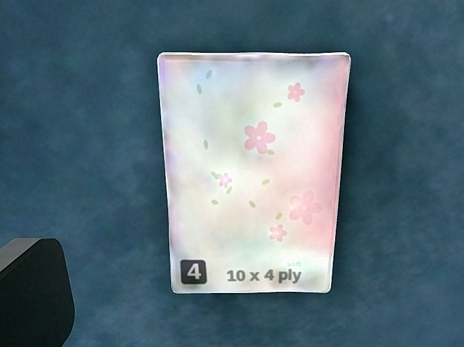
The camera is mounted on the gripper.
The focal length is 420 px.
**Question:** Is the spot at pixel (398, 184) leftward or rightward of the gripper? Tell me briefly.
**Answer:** Confirmed: right.

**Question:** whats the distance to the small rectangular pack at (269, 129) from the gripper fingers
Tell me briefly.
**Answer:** About 44 millimetres from the small rectangular pack at (269, 129).

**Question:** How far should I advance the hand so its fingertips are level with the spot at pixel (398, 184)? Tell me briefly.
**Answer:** Estimated 63 millimetres.

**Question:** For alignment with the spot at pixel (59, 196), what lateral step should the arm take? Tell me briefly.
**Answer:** 75 millimetres left or so.

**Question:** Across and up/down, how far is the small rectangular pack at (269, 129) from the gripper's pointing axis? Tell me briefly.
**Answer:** Shift 1 millimetre left and 23 millimetres up.

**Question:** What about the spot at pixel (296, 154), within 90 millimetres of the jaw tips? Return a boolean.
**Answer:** True

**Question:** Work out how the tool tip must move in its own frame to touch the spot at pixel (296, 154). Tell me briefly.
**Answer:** You'd move 7 millimetres right, 16 millimetres up and 37 millimetres forward.

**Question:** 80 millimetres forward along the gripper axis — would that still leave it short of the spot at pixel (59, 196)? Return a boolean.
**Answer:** False

